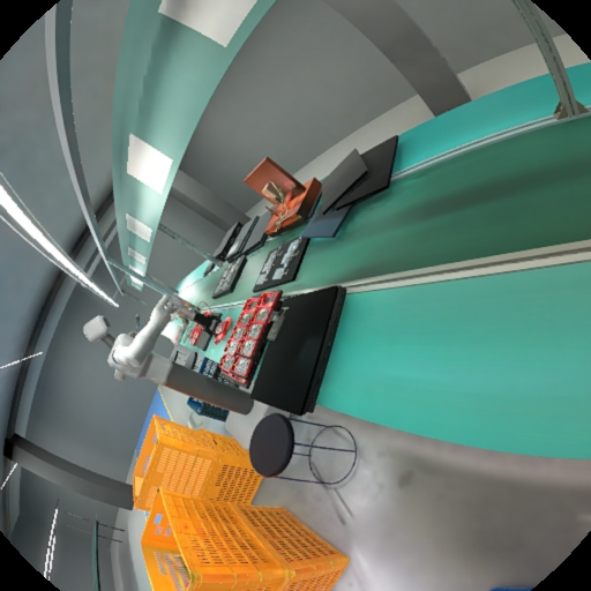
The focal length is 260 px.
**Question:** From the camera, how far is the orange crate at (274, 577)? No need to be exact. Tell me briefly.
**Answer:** Its depth is about 57 centimetres.

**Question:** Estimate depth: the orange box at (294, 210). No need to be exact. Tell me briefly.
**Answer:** Estimated at 118 centimetres.

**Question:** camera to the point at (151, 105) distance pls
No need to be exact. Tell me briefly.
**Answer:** I'd estimate 55 centimetres.

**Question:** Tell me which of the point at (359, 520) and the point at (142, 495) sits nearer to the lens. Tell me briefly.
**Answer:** Pretty sure it's the point at (359, 520).

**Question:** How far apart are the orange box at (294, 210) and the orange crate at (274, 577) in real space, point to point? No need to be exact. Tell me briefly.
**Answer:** 161 centimetres

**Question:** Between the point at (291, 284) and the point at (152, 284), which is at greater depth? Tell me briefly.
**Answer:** The point at (152, 284) is the more distant one.

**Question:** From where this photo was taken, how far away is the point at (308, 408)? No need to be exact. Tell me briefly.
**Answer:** The camera is 58 centimetres from the point at (308, 408).

